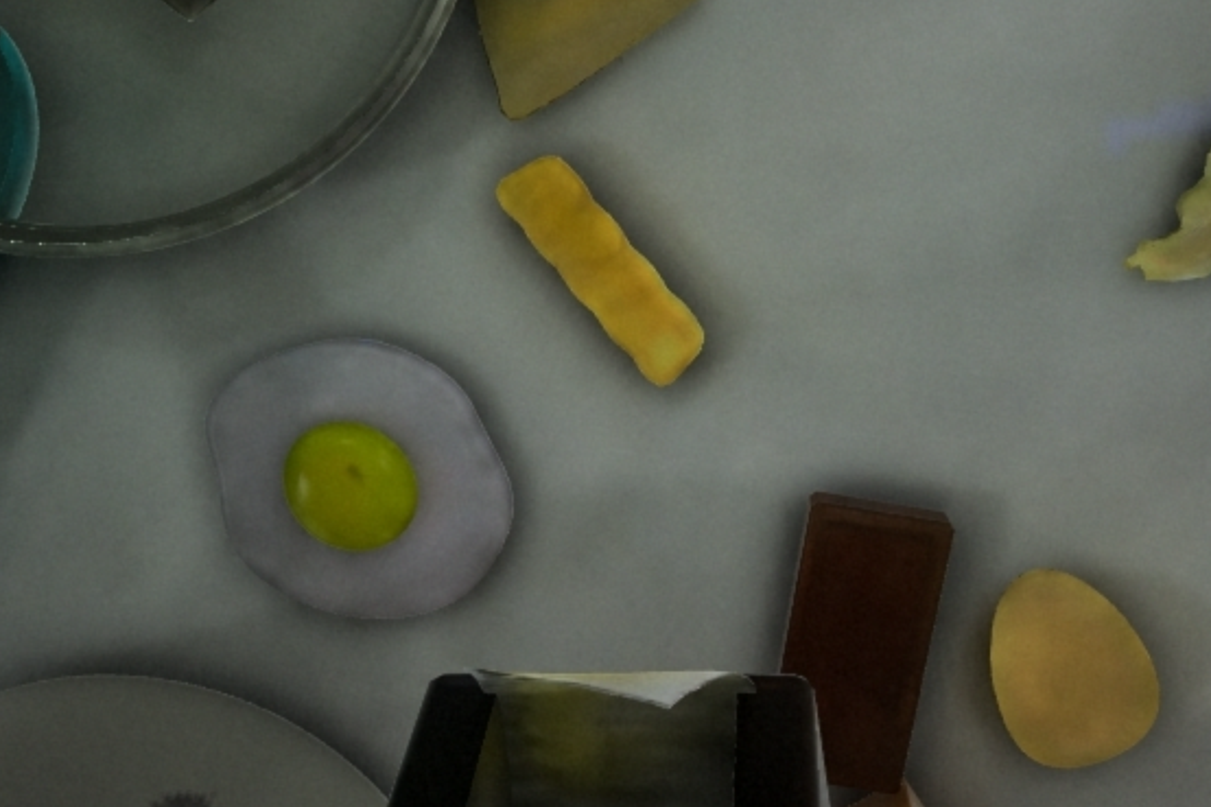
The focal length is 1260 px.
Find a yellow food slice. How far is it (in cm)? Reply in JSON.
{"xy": [1078, 668], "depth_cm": 28.6}
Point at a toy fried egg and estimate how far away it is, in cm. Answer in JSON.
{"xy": [320, 484], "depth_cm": 28.1}
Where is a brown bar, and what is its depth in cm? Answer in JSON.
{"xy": [873, 547], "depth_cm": 28.0}
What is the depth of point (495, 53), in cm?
26.4
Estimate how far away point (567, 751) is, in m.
0.123
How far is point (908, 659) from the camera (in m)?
0.287
